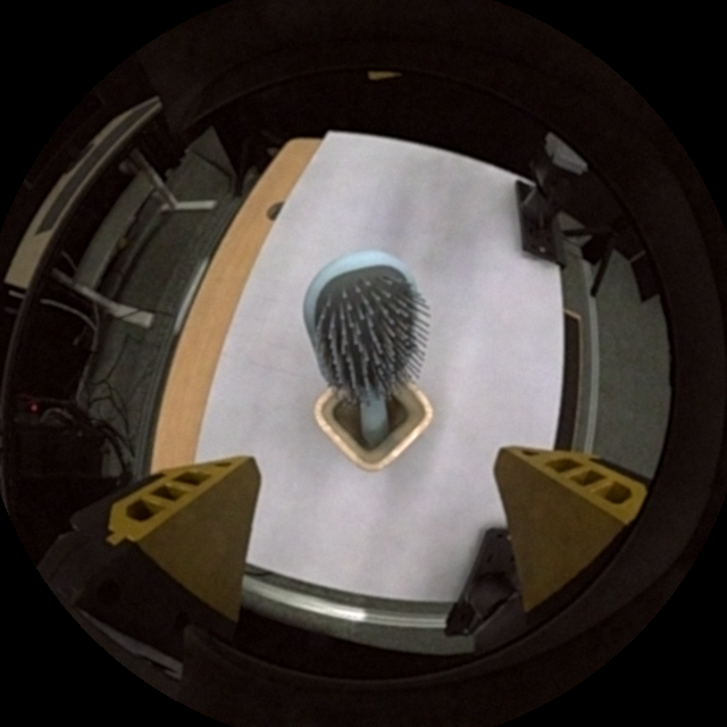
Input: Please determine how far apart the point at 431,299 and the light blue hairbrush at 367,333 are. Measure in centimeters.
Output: 22.4 centimeters.
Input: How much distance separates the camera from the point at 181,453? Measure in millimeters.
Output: 319 millimeters.
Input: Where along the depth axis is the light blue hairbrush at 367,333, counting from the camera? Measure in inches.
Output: 6.1 inches.
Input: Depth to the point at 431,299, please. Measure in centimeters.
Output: 34.8 centimeters.
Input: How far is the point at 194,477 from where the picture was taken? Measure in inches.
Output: 2.8 inches.
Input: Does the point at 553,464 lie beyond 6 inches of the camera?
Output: No.
